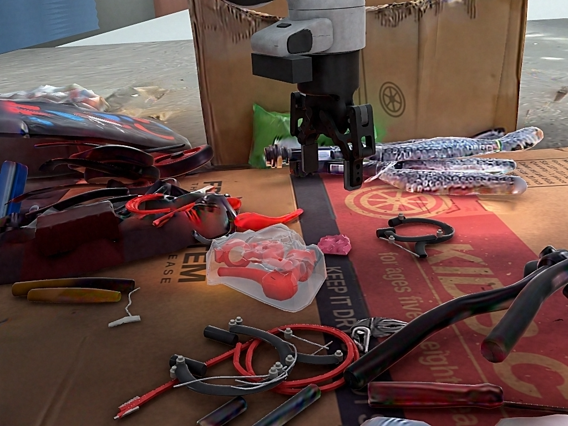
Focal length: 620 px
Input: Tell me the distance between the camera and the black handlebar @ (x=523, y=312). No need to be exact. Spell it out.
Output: Fifty-two centimetres
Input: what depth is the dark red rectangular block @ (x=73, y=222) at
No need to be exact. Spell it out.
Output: Seventy-nine centimetres
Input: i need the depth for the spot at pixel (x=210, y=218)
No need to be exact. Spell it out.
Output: Eighty-nine centimetres
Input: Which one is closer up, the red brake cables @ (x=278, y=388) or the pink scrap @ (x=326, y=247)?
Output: The red brake cables
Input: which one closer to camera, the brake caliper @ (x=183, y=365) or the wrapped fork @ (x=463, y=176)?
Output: The brake caliper
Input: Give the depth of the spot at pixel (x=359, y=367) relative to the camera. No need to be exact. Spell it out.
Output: Fifty-four centimetres
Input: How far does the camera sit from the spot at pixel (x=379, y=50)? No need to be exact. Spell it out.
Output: One hundred nineteen centimetres
